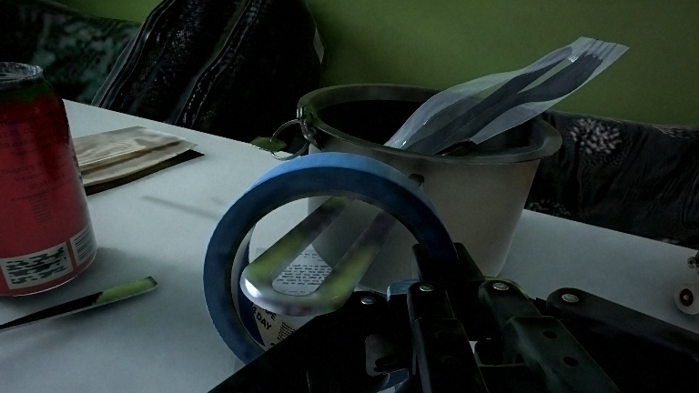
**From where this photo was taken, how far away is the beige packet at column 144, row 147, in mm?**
411 mm

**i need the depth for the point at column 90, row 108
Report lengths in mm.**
546 mm

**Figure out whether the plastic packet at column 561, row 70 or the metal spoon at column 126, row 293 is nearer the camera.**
The metal spoon

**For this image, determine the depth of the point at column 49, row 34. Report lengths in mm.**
1085 mm

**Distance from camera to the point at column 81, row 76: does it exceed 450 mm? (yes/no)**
Yes

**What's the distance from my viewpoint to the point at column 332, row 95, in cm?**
31.5 cm

